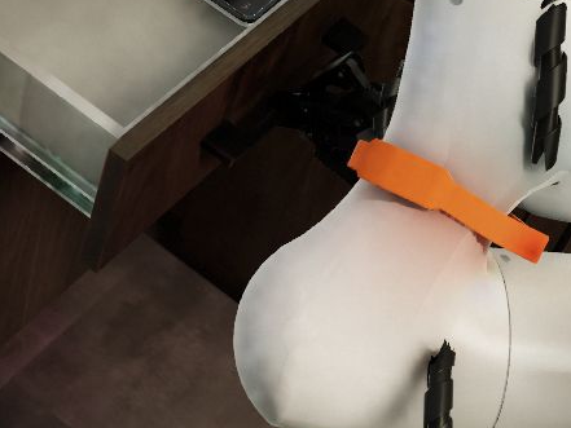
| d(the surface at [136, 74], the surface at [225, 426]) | 0.76 meters |
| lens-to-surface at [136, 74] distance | 1.53 meters |
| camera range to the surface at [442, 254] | 0.84 meters |
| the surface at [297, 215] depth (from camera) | 2.05 meters |
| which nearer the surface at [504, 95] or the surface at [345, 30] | the surface at [504, 95] |
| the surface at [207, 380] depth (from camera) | 2.21 meters |
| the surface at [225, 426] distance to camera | 2.18 meters |
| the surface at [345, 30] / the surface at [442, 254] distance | 0.76 meters |
